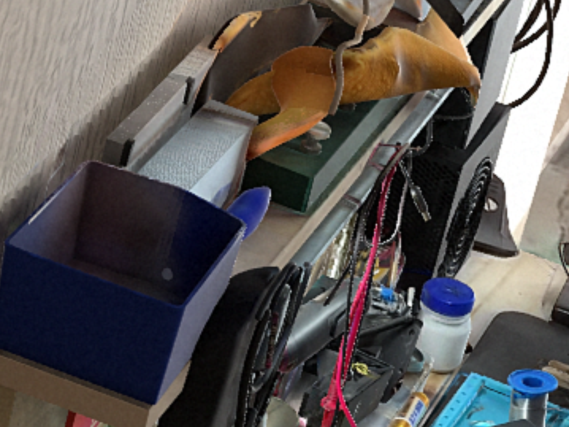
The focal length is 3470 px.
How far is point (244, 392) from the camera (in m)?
2.17
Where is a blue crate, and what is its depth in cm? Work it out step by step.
Position in the image: (91, 227)
Edge pixels: (7, 237), (210, 312)
Size in the image = √((210 - 7)² + (312 - 237)²) = 216 px
Actual size ≈ 13.4 cm
Depth = focal length × actual size / size in the image = 3470 × 13.4 / 216 = 215.3 cm
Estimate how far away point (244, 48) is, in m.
2.38
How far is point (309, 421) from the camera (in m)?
2.65
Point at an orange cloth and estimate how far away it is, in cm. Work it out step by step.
Position in the image: (286, 73)
Edge pixels: (217, 32), (323, 117)
Size in the image = √((323 - 217)² + (117 - 32)²) = 136 px
Actual size ≈ 9.6 cm
Depth = focal length × actual size / size in the image = 3470 × 9.6 / 136 = 244.9 cm
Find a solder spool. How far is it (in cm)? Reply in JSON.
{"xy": [528, 383], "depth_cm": 276.4}
